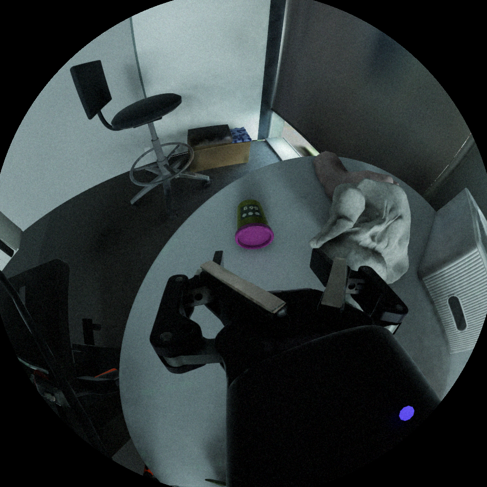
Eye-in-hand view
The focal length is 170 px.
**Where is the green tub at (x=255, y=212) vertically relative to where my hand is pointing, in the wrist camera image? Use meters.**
Go 0.028 meters up.

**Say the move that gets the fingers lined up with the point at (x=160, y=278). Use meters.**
Slide 0.136 meters to the left and 0.054 meters down.

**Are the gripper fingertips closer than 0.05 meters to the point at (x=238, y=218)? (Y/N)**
N

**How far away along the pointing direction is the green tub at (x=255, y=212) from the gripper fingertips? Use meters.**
0.060 meters.

